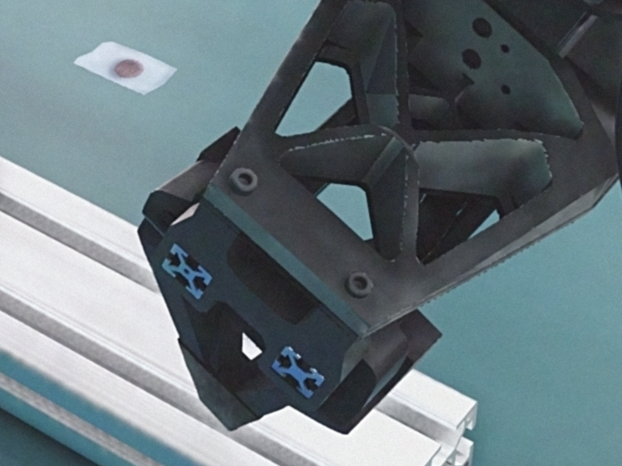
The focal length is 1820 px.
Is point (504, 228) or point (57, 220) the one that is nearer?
point (504, 228)

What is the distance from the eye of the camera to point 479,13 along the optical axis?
0.353 metres

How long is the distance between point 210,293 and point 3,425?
193mm

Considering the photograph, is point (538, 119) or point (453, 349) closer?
point (538, 119)

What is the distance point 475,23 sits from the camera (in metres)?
0.356

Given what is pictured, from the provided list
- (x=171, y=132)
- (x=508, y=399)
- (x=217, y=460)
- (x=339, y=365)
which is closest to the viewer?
(x=339, y=365)

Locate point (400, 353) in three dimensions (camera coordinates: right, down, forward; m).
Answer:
(0.018, 0.024, 0.357)

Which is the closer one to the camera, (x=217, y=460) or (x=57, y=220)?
(x=217, y=460)

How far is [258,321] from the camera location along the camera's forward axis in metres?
0.350

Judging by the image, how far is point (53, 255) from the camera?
1.756 ft

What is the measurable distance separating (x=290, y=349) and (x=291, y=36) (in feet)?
1.044

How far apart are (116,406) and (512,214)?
0.182 metres

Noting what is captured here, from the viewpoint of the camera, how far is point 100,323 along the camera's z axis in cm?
51.6

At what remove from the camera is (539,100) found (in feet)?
1.166

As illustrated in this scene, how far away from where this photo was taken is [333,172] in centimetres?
35.0

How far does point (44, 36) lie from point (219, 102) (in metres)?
0.073

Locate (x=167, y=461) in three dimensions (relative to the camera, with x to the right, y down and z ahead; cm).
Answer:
(-3.9, 6.2, 49.1)

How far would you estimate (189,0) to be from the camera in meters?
0.669

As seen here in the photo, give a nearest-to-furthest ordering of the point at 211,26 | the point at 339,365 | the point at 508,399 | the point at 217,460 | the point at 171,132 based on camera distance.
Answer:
1. the point at 339,365
2. the point at 217,460
3. the point at 508,399
4. the point at 171,132
5. the point at 211,26

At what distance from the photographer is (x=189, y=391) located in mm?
500

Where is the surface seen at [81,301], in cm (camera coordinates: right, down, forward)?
(-6.6, 2.0, 52.2)

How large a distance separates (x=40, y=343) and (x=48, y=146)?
0.120 m

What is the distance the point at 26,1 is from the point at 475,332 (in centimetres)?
22.4
